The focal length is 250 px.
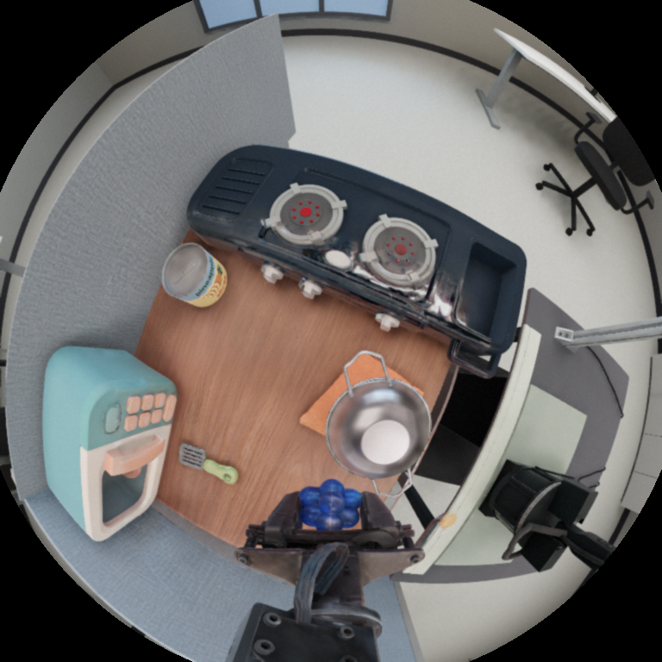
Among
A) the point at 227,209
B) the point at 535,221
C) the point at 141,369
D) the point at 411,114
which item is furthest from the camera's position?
the point at 411,114

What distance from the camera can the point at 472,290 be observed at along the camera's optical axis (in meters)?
0.274

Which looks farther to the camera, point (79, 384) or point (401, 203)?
point (401, 203)

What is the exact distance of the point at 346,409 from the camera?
0.190m

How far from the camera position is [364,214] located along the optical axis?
0.838 feet

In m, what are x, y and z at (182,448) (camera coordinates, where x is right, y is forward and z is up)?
(-0.195, 0.258, -0.154)

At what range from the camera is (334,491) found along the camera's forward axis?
0.458ft

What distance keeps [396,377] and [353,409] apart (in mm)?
100

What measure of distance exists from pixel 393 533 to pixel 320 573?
0.163 feet

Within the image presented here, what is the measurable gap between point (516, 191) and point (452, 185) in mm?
512

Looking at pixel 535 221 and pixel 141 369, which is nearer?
pixel 141 369

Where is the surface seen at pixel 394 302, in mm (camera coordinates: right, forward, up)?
(63, 241, 29)

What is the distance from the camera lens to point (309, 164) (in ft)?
0.853

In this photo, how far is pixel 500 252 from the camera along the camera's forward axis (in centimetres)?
24.6

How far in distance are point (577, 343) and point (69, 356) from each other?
2.166ft

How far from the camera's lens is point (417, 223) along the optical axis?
255 millimetres

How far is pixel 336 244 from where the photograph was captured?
0.251 m
